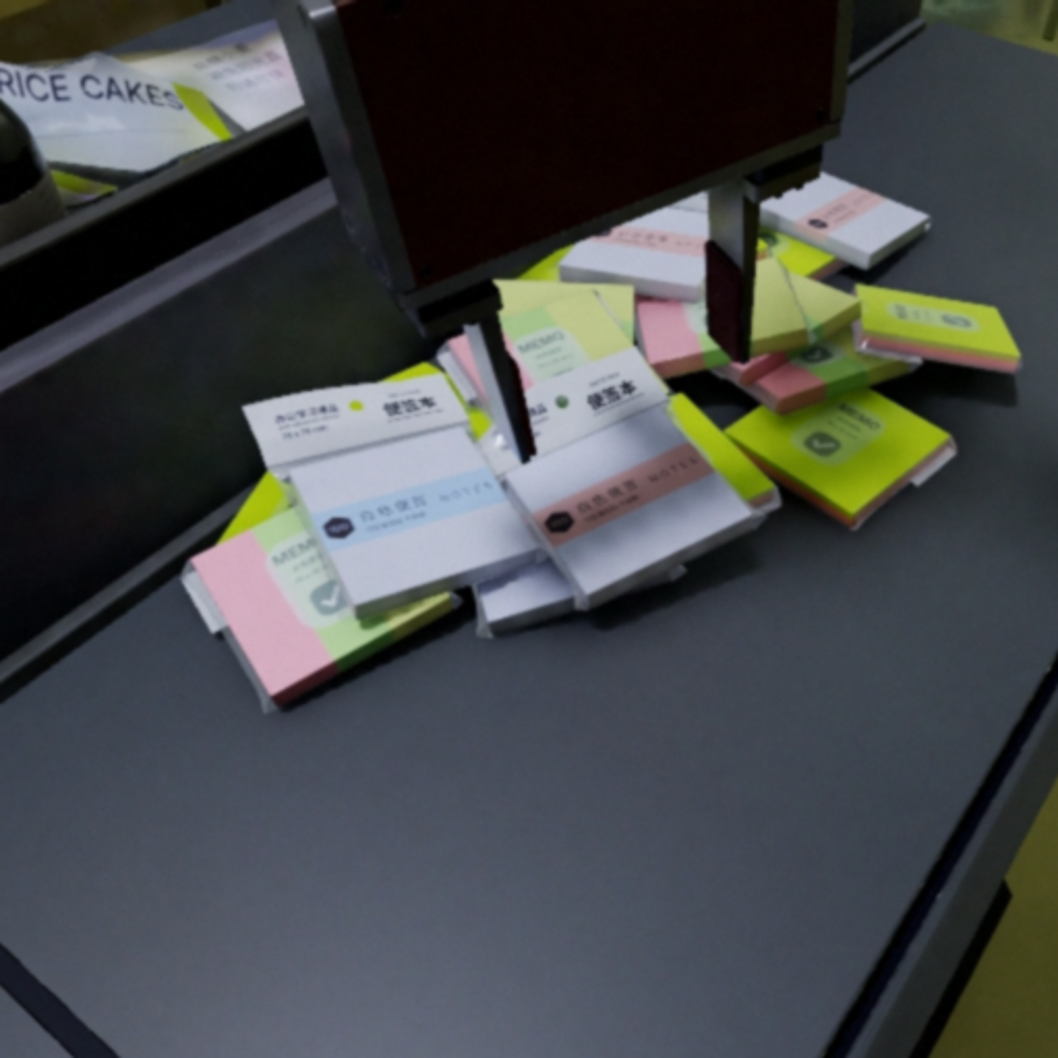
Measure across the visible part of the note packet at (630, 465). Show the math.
Actual size ≈ 8.2 cm
Edges: (531, 527), (685, 431)
Size in the image = sqrt((685 - 531)^2 + (527 - 431)^2) = 181 px
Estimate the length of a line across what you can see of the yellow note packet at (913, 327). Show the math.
Actual size ≈ 7.8 cm
Edges: (857, 318), (1014, 344)
Size in the image = sqrt((1014 - 857)^2 + (344 - 318)^2) = 159 px
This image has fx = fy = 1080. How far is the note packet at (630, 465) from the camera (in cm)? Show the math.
Distance from the camera = focal length * actual size / size in the image = 1080 * 8.2 / 181 = 48.9 cm
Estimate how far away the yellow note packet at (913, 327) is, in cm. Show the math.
Distance from the camera = focal length * actual size / size in the image = 1080 * 7.8 / 159 = 53.0 cm
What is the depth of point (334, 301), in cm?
48.4
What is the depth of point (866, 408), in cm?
52.6
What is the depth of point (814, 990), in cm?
34.9
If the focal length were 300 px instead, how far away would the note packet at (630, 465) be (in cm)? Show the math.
Distance from the camera = focal length * actual size / size in the image = 300 * 8.2 / 181 = 13.6 cm
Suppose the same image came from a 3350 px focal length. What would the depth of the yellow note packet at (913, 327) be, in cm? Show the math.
Distance from the camera = focal length * actual size / size in the image = 3350 * 7.8 / 159 = 164.3 cm
